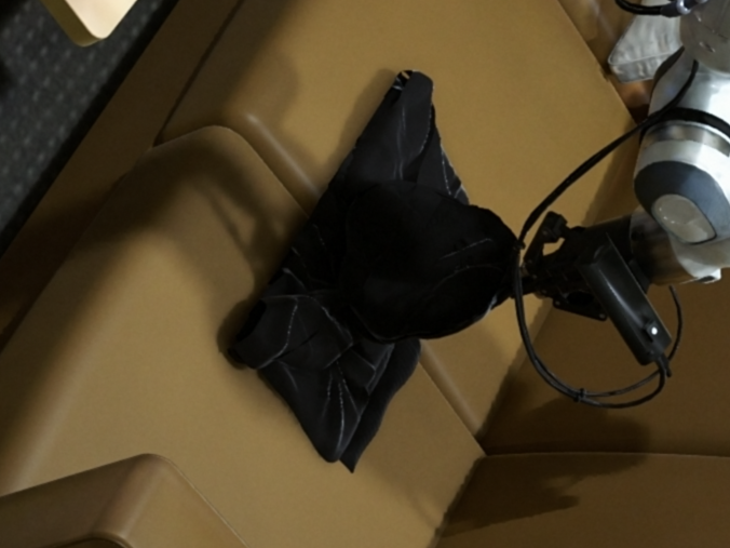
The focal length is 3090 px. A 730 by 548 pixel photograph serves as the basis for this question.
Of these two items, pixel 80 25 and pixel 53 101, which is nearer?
pixel 80 25

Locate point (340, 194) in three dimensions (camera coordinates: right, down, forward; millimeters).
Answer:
(-26, -84, 3259)

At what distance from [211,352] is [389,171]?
1.093 ft

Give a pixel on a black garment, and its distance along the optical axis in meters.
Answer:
[343,339], 3.159 meters

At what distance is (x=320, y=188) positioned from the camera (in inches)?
128.93

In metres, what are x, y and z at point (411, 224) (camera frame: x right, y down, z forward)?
(0.050, -0.053, 3.270)

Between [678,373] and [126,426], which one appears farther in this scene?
[678,373]

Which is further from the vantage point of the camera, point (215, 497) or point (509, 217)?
point (509, 217)

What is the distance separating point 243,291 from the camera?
3.13 metres

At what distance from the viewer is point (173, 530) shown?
2.63 metres

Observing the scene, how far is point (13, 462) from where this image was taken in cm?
286.4

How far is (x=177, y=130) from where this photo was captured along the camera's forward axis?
3285 mm

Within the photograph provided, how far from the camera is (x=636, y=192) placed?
2.98 meters

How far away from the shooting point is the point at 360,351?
126.90 inches

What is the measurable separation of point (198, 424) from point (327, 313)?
0.676 feet

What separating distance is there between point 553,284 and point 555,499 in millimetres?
245

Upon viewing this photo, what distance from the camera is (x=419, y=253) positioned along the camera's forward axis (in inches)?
127.68

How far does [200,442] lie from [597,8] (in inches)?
38.28
